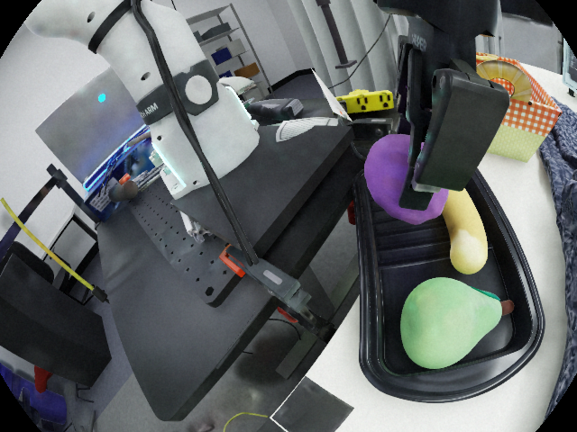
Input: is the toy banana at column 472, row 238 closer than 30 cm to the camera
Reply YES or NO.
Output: YES
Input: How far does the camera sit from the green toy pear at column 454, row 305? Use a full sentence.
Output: The depth of the green toy pear at column 454, row 305 is 9.6 cm.
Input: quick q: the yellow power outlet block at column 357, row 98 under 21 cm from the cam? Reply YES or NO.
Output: NO
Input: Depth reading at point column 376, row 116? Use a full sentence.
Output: In this image, the depth of point column 376, row 116 is roughly 34.2 cm.
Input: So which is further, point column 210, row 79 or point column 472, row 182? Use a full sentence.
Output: In terms of distance to the camera, between point column 210, row 79 and point column 472, row 182 the larger belongs to point column 210, row 79.
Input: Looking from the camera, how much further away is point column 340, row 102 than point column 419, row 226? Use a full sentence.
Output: Point column 340, row 102 is farther from the camera than point column 419, row 226 by 12.2 cm.
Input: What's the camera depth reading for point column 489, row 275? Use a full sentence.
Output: Point column 489, row 275 has a depth from the camera of 14.0 cm.
